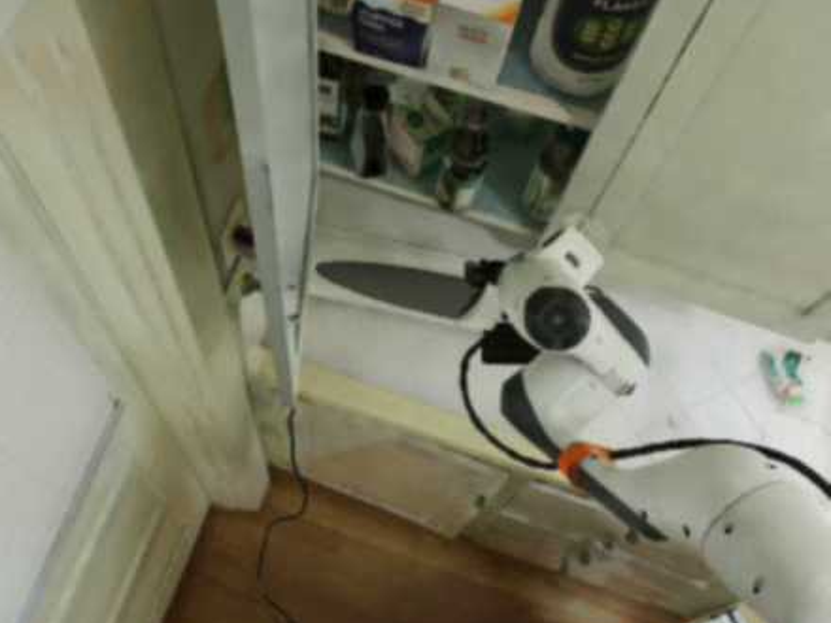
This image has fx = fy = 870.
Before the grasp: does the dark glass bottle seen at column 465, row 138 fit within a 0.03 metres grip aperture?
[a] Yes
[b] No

b

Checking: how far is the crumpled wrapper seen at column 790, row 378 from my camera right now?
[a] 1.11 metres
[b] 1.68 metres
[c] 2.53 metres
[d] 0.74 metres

b

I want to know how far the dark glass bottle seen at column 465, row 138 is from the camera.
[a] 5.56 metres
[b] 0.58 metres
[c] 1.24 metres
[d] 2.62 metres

c

